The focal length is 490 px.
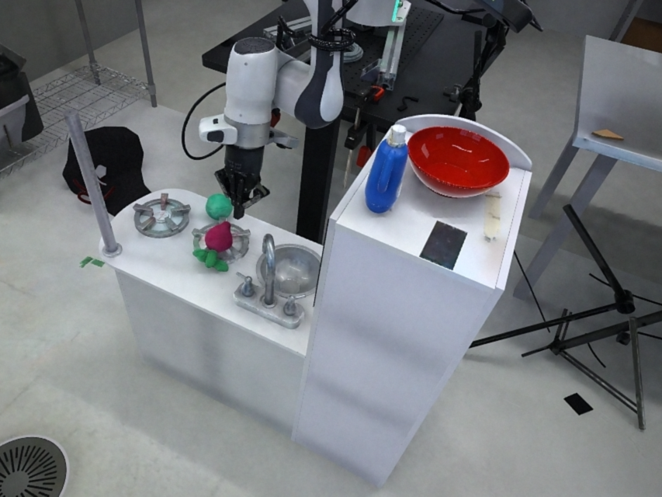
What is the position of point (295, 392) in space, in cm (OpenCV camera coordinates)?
(-8.2, 33.0, 111.1)

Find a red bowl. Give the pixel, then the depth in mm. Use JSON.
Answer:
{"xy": [476, 158], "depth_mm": 817}

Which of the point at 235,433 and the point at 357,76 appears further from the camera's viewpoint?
the point at 235,433

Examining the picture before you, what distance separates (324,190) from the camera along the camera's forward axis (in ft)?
4.565

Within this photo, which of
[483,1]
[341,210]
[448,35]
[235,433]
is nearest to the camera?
[341,210]

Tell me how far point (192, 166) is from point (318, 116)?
51.28 inches

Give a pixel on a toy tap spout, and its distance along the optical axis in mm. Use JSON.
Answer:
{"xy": [269, 261], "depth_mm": 942}

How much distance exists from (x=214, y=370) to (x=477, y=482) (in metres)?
0.740

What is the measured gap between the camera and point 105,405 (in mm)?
1283

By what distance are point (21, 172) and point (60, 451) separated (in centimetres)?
119.5

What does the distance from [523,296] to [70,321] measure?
149.1 centimetres

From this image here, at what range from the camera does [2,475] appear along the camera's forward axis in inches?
44.61

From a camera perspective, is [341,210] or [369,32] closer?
[341,210]

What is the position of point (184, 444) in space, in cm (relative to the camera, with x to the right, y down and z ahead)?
(-38.0, 50.7, 124.2)

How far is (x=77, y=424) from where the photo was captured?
4.069ft

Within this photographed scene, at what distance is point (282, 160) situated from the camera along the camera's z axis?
7.008 feet

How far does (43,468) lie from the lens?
115.6 cm

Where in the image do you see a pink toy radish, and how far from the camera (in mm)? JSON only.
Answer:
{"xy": [223, 238], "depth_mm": 1077}

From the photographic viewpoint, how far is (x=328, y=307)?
0.843 metres

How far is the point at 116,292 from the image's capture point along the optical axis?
1541mm

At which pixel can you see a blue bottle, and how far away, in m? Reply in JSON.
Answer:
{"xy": [378, 201], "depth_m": 0.703}
